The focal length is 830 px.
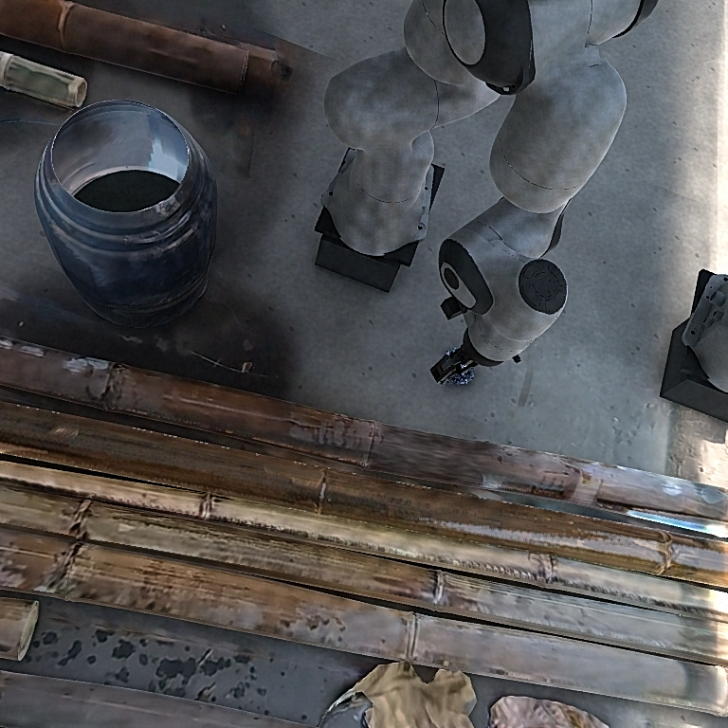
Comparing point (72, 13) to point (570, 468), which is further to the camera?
point (72, 13)

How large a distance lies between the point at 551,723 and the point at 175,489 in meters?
0.664

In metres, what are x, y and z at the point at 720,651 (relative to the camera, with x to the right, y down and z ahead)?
(0.553, 0.446, 1.289)

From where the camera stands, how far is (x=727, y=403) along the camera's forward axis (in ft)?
4.701

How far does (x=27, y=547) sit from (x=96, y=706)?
0.236 m

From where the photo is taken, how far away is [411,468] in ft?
4.294

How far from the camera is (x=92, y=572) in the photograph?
1158mm

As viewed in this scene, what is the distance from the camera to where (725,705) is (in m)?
1.256

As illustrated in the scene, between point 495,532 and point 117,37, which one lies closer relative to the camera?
point 495,532

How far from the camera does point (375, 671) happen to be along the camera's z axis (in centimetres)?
122.6

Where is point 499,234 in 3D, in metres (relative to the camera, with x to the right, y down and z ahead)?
(0.176, -0.169, 1.087)

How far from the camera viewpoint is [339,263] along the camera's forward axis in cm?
143.5

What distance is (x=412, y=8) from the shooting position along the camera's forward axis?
930 millimetres

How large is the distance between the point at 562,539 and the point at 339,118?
718mm

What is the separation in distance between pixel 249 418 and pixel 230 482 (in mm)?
105

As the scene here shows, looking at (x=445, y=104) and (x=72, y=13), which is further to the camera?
(x=72, y=13)

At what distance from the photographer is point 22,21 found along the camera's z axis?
146.4 cm
